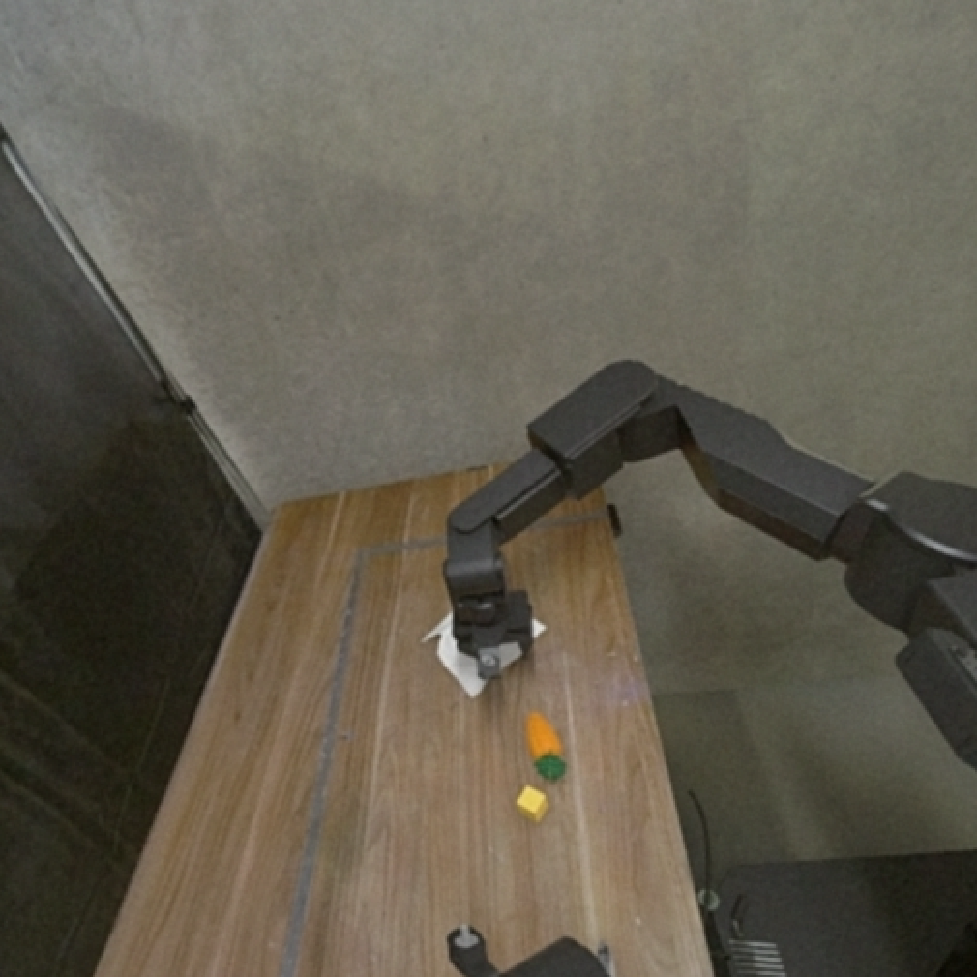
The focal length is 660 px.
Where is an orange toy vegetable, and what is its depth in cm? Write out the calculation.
Position in the image: (542, 741)
Edge pixels: (533, 712), (556, 781)
Span in the image = √((556 − 533)² + (781 − 712)²) = 73 px
Real span ≈ 9.6 cm
Distance from the camera = focal length × real span / span in the image = 660 × 9.6 / 73 = 86.8 cm
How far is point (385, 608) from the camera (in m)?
1.195
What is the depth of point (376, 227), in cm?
115.9
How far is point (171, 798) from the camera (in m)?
1.014
